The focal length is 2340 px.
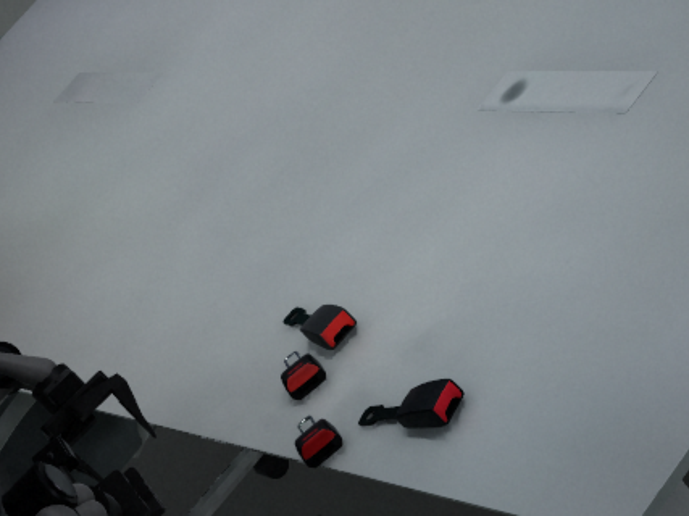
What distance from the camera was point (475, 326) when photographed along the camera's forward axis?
8.984 ft

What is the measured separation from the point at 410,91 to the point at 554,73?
0.289 meters

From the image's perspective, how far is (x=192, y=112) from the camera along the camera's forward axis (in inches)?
146.31

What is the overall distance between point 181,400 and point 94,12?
147.1cm

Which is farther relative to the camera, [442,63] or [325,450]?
[442,63]

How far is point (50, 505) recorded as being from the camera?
246.3 cm

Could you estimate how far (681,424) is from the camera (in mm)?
2364

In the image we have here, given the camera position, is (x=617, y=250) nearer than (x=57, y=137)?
Yes

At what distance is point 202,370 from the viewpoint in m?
3.070

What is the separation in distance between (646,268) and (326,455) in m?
0.432

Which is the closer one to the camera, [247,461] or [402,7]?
[402,7]

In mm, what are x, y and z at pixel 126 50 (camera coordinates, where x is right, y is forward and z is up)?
(-381, 4095, 362)

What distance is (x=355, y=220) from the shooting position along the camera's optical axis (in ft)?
10.214

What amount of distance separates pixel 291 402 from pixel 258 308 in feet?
0.845

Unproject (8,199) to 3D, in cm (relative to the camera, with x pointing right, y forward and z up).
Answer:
(-56.2, 392.6, 9.9)

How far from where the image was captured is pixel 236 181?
342.9cm

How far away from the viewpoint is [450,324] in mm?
2774
